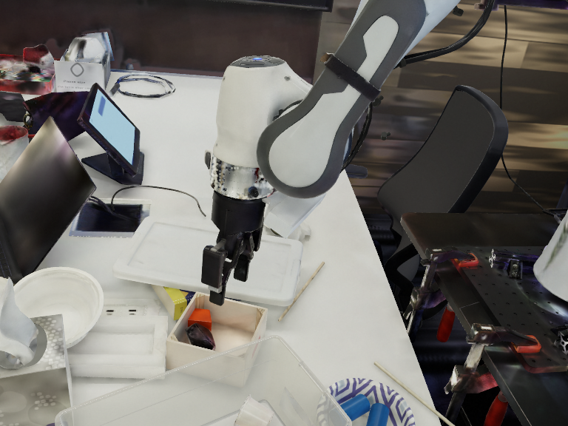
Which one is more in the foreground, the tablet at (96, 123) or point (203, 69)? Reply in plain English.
Of the tablet at (96, 123) and point (203, 69), nearest the camera position is the tablet at (96, 123).
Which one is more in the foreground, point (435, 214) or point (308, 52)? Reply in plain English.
Of point (435, 214) and point (308, 52), nearest the camera position is point (435, 214).
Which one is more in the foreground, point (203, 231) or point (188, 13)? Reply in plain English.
Of point (203, 231) and point (188, 13), nearest the camera position is point (203, 231).
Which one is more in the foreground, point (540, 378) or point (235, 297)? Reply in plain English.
Of point (540, 378) and point (235, 297), nearest the camera position is point (540, 378).
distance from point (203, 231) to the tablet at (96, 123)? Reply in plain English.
distance from point (203, 231) to the tablet at (96, 123) is roughly 38 cm
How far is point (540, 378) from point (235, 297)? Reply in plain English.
The estimated distance from point (235, 297) to point (540, 378) is 52 cm.
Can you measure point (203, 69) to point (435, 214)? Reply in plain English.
In the real scene, point (203, 69) and point (435, 214) are separated by 127 cm, point to point.
